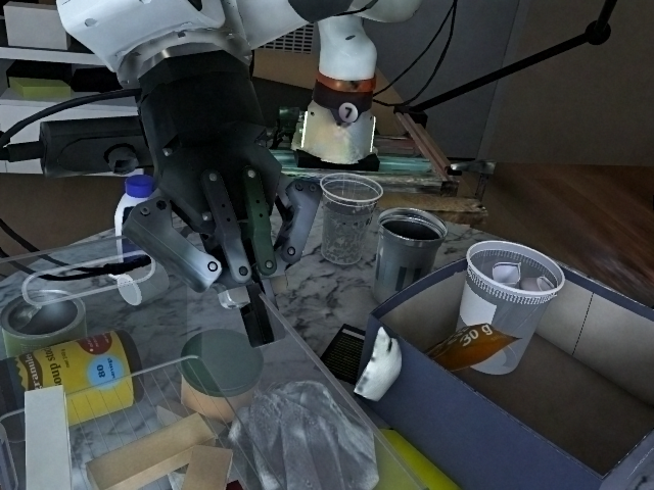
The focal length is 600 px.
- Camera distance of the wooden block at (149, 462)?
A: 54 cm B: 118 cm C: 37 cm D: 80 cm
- C
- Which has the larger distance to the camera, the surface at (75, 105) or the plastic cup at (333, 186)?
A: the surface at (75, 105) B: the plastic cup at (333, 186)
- B
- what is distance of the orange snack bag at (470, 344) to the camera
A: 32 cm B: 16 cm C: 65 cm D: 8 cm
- C
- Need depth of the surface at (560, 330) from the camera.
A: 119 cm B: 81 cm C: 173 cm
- B
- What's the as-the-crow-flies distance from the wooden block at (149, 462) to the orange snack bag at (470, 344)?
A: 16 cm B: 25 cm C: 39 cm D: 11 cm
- C
